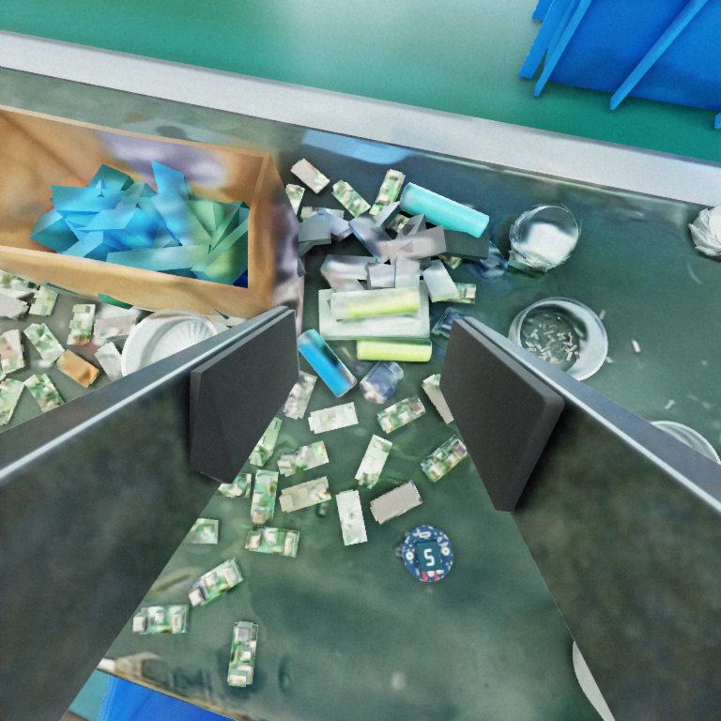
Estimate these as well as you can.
distance from the circuit board at pixel x=83, y=312 to the green battery at pixel x=418, y=344 (inches): 10
range to the circuit board at pixel x=83, y=312 (inches): 7
nearer the camera, the point at x=450, y=389 or the green battery at pixel x=418, y=344: point at x=450, y=389
farther from camera (the point at x=125, y=298 vs the point at x=643, y=238): point at x=643, y=238
the point at x=268, y=205 z-depth (inches): 5
